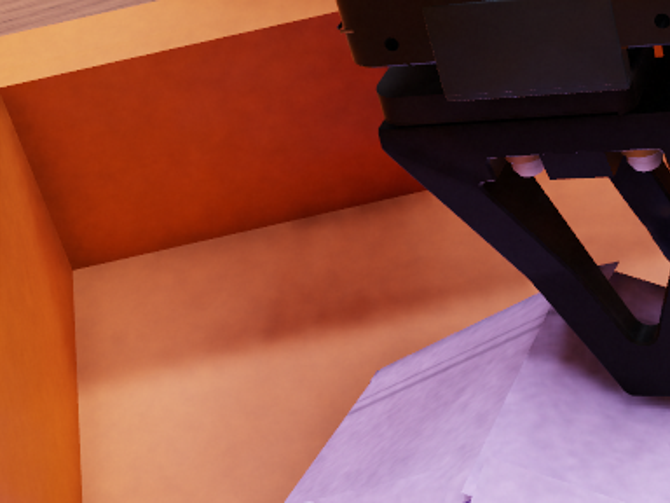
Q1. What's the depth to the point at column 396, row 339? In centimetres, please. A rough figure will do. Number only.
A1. 43

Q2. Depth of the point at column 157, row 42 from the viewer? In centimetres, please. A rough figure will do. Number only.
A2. 43

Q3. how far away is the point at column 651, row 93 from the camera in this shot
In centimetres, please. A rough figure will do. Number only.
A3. 28

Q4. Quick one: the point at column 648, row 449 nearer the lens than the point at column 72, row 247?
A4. yes

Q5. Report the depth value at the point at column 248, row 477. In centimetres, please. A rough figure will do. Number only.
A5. 41

